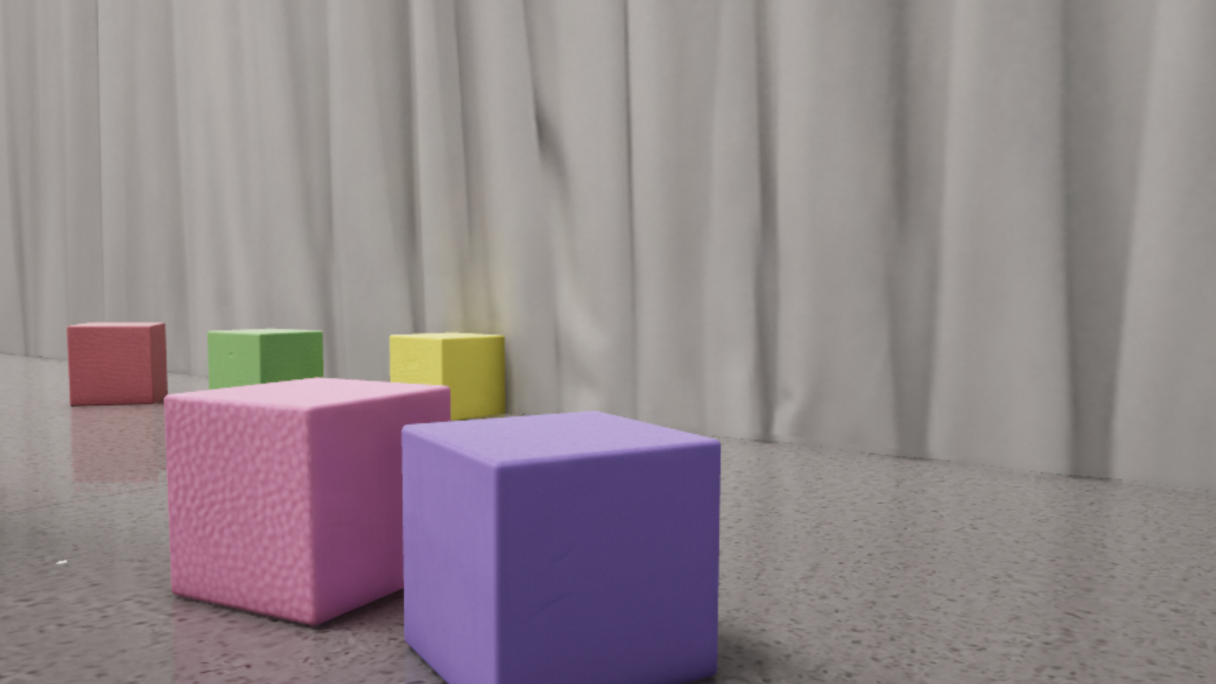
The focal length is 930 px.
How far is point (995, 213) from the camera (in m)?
0.435
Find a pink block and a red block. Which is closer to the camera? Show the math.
Pink block: pixel (277, 455), depth ≈ 23.1 cm
Red block: pixel (141, 361), depth ≈ 64.9 cm
Compare the depths: 23.1 < 64.9
Answer: pink block
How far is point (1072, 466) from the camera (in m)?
0.424
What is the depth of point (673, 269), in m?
0.538
